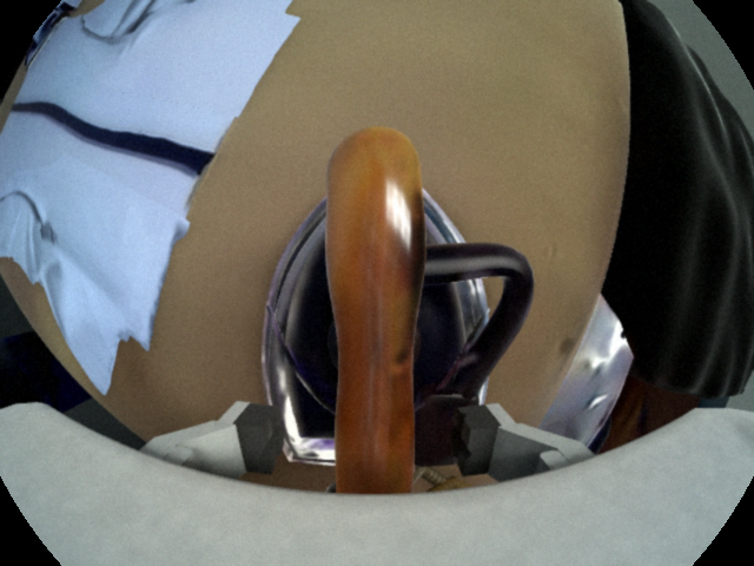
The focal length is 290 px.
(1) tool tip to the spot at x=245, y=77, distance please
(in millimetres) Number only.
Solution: 246
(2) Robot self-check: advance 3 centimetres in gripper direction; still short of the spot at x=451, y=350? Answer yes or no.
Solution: Yes.
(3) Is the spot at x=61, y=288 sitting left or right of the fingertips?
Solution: left
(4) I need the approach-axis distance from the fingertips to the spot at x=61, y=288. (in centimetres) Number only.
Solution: 9.7
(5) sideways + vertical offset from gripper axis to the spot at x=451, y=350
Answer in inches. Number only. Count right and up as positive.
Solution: (1.6, 0.4)
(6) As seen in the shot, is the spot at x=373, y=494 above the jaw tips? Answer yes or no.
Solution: No.
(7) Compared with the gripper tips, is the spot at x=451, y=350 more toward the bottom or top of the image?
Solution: Top.
